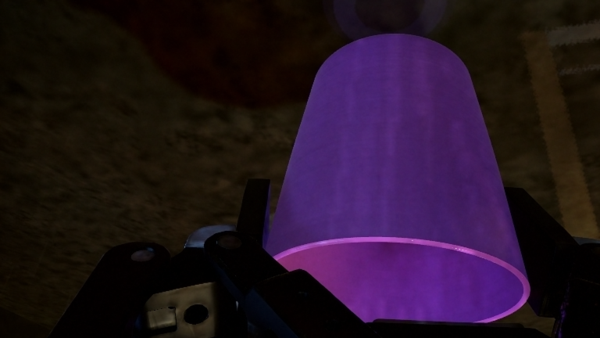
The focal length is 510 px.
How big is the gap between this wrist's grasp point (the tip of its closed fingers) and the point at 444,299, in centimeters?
4.1

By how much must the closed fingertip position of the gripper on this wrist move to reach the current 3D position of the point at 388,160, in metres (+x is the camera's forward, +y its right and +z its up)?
(-0.040, -0.003, 0.013)

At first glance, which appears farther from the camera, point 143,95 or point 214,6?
point 143,95

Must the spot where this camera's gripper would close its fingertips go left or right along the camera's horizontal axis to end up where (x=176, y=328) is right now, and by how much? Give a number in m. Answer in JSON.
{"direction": "left", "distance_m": 0.053}

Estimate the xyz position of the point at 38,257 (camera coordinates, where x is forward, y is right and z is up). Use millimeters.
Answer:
(429, -220, -75)

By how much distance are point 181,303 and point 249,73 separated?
0.13m

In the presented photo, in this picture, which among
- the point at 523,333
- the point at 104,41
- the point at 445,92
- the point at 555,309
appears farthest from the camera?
the point at 104,41

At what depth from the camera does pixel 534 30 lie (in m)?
0.19

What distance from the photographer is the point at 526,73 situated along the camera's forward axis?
0.21 m

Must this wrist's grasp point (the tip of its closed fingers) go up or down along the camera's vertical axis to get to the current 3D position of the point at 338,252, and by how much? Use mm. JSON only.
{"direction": "down", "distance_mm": 20}

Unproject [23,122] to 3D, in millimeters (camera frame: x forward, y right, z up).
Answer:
(270, -147, 25)

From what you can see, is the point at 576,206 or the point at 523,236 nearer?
the point at 523,236

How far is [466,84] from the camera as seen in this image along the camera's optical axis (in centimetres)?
16.1

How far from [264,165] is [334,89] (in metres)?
0.13

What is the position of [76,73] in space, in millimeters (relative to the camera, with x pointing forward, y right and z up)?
(235, -103, 44)

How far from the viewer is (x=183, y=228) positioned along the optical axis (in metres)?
0.36

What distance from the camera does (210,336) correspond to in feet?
0.38

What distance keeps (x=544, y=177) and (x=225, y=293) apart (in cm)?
21.4

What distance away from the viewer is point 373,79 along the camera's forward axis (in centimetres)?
15.2

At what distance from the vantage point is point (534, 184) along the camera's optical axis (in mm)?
275

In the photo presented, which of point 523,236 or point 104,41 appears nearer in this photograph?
point 523,236

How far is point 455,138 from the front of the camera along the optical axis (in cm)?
13.9

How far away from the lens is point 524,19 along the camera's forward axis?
0.19m

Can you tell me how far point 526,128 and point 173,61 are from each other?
16.4cm

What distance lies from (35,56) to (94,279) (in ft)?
0.54

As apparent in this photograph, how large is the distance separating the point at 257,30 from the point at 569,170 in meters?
0.17

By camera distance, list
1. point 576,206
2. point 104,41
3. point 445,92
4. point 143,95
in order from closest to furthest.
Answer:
1. point 445,92
2. point 104,41
3. point 143,95
4. point 576,206
